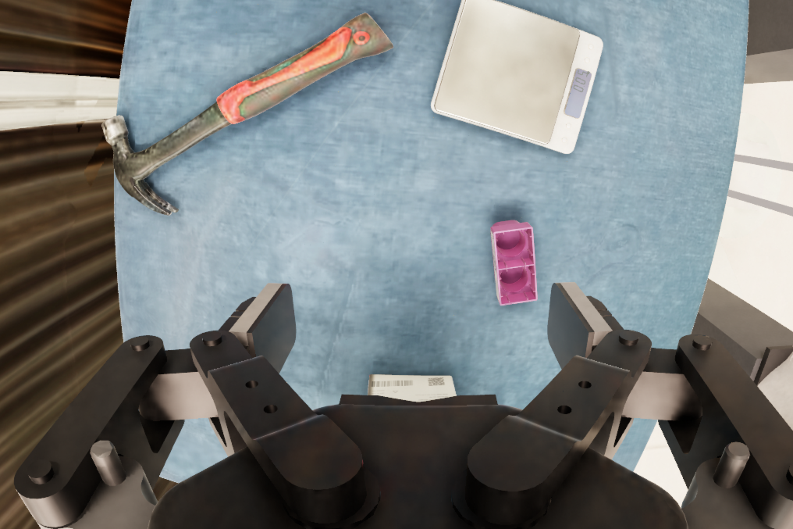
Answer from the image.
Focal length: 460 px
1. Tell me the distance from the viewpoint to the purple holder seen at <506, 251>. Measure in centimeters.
About 38.7 cm from the camera.
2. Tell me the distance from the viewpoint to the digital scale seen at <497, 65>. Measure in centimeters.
About 35.0 cm from the camera.
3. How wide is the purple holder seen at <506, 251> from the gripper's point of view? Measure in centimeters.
Around 3.4 cm across.
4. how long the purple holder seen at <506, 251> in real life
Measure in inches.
I make the purple holder seen at <506, 251> about 2.7 in.
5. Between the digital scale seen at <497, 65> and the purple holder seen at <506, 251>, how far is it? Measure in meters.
Just about 0.155 m.
